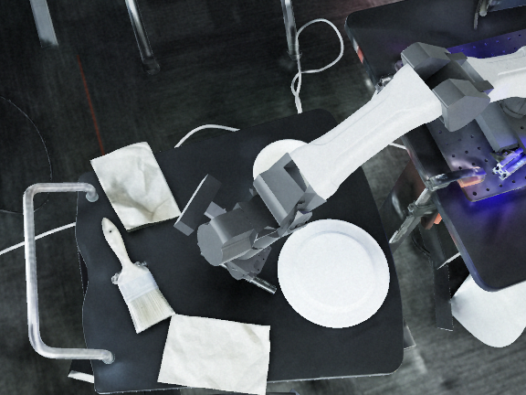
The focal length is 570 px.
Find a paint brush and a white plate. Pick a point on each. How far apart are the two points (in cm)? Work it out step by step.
Paint brush: at (142, 287), depth ~ 93.4 cm
White plate: at (325, 261), depth ~ 97.3 cm
Gap in the image plane ~ 30.7 cm
Depth gap = 97.3 - 93.4 = 3.9 cm
Straight-line distance = sqrt(gap in the image plane**2 + depth gap**2) = sqrt(30.7**2 + 3.9**2) = 30.9 cm
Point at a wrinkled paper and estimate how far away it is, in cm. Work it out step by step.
Pixel: (211, 367)
Opposite edges: (164, 347), (268, 360)
Apparent span = sqrt((268 - 164)**2 + (360 - 347)**2) = 105 px
Physical span ~ 16.6 cm
Depth = focal length * physical span / apparent span = 570 * 16.6 / 105 = 90.1 cm
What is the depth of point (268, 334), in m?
0.91
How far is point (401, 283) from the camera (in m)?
1.71
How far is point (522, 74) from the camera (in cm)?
80.8
